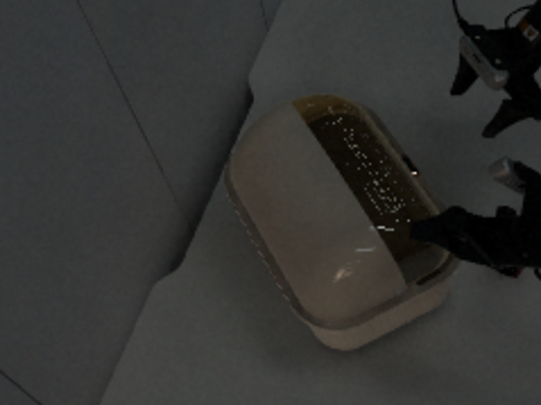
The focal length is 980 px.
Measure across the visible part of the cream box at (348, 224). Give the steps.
True span ≈ 37.3 cm
Opposite edges: (277, 104), (407, 323)
Span in the image = √((407 - 277)² + (323 - 104)²) = 255 px
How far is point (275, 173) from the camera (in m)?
1.378
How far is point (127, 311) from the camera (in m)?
1.538
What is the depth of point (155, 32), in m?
1.405
